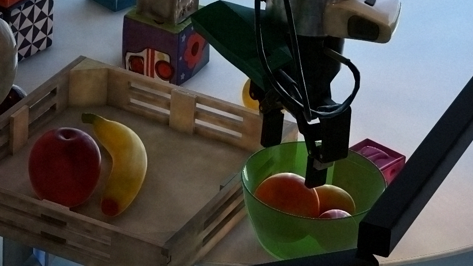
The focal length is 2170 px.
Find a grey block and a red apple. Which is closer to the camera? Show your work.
Grey block: at (175, 4), depth: about 251.6 cm
Red apple: at (58, 150), depth: about 226.6 cm
Compare the depths: 226.6 < 251.6
Answer: red apple
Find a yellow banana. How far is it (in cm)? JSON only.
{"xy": [125, 165], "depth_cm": 231.3}
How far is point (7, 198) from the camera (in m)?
2.225
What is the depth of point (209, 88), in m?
2.568
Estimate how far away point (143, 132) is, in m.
2.454
